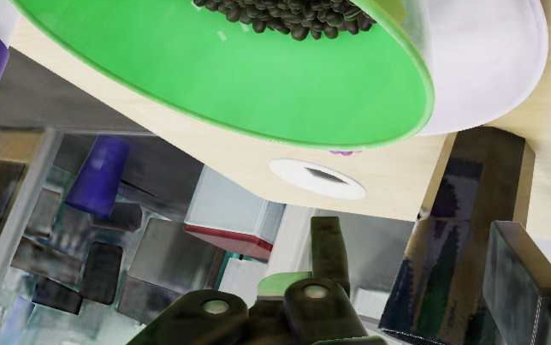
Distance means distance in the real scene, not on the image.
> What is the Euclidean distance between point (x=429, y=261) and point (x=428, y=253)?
0.5 centimeters.
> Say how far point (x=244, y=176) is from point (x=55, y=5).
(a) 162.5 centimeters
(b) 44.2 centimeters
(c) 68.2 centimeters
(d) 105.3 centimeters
(b)
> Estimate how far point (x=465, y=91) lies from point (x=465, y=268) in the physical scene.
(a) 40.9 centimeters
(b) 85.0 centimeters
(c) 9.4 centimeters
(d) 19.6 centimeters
(c)
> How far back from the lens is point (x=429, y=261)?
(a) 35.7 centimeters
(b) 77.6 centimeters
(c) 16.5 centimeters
(a)
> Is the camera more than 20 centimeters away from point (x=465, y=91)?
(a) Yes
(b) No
(a)
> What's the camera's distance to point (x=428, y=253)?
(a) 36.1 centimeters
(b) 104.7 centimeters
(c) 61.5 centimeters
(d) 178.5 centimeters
(a)
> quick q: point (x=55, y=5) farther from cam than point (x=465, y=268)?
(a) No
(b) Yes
(a)
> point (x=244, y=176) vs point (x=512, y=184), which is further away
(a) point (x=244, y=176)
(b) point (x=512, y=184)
(a)
